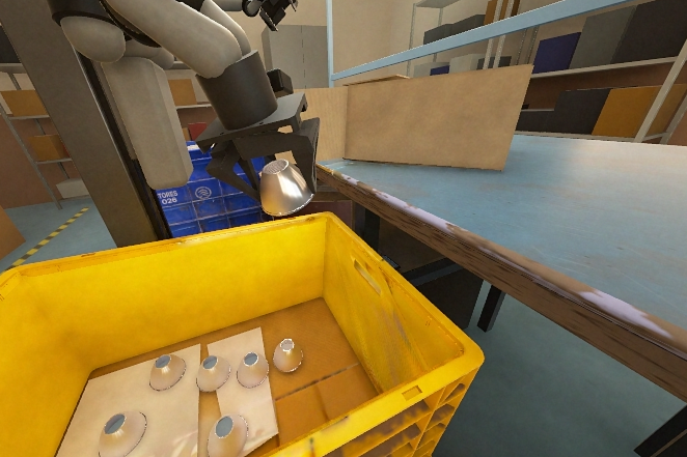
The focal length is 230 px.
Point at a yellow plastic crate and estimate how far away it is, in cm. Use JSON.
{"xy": [23, 334], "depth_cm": 38.5}
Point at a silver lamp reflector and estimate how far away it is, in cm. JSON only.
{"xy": [287, 178], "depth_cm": 25.7}
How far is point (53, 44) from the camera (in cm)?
45.1
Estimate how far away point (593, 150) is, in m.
0.532
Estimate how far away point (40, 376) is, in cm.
40.3
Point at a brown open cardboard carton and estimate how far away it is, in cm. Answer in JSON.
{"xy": [437, 107], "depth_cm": 45.3}
